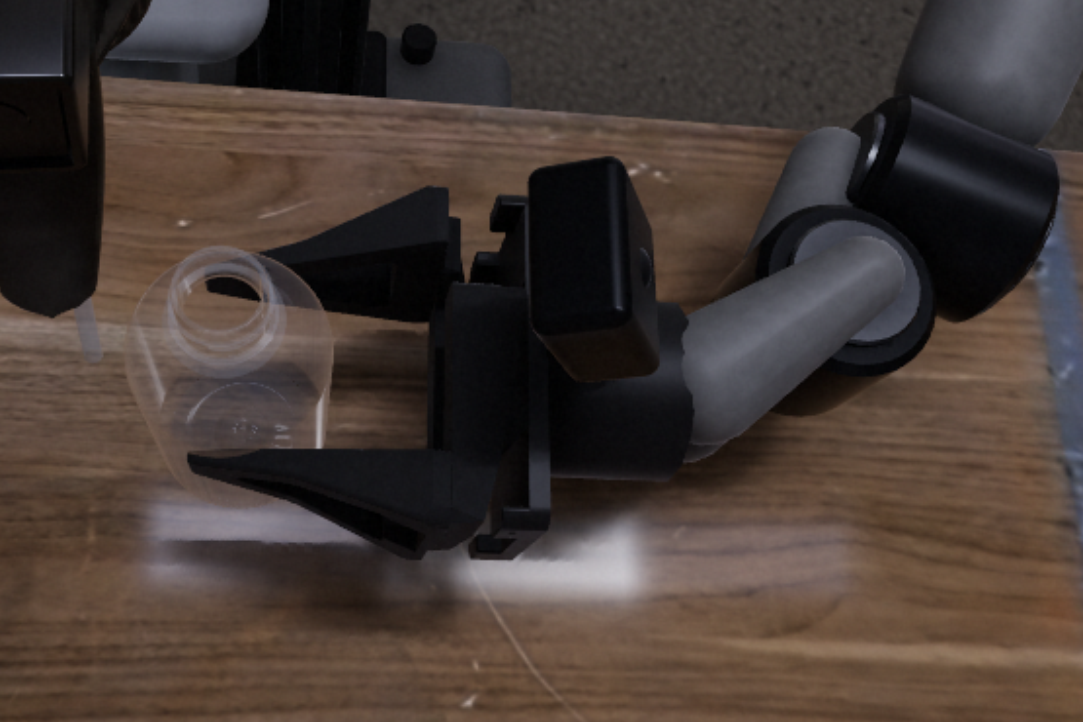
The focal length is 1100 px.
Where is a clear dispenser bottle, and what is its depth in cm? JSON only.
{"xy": [231, 360], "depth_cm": 28.7}
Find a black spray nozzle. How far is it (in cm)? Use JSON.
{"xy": [4, 108], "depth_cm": 8.5}
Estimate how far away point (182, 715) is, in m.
0.373
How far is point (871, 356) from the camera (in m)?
0.332
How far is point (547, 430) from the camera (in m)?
0.306
